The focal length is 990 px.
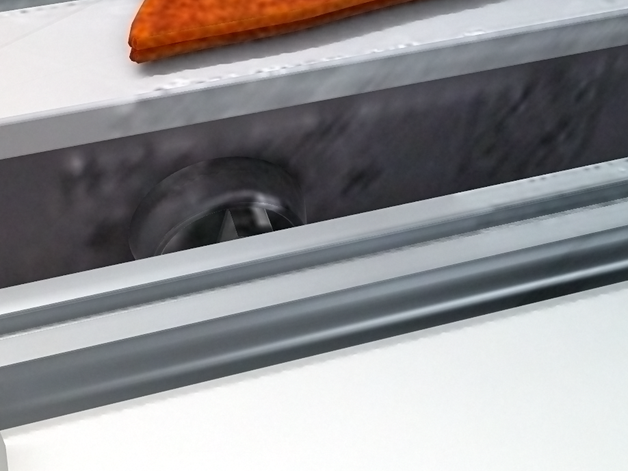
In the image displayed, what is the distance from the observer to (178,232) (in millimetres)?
255

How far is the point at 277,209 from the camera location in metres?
0.26

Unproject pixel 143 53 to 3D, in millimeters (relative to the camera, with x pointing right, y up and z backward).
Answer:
(-41, 43, -234)

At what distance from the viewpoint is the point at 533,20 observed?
257 millimetres

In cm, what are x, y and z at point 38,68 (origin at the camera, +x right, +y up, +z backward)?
(-6.7, 4.0, -24.0)

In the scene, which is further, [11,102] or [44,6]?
[44,6]

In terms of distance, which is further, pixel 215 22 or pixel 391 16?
pixel 391 16

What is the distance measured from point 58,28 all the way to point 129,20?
1.8cm

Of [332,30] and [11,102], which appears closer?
[11,102]

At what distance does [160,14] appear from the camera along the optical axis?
234 mm

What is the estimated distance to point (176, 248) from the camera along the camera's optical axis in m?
0.26

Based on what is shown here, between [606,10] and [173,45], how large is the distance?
11.5 centimetres

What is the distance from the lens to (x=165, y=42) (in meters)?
0.23

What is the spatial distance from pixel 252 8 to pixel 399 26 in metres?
0.04

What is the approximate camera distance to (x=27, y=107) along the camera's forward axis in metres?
0.23

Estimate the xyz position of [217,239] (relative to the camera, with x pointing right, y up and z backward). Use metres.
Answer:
(-0.026, -0.001, -0.262)

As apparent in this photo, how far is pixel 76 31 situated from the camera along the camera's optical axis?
0.819 ft

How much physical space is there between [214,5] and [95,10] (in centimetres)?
3.8

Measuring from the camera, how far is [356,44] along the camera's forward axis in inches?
9.80

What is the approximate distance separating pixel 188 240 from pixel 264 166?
1.11 inches

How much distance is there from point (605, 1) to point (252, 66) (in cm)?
9.7
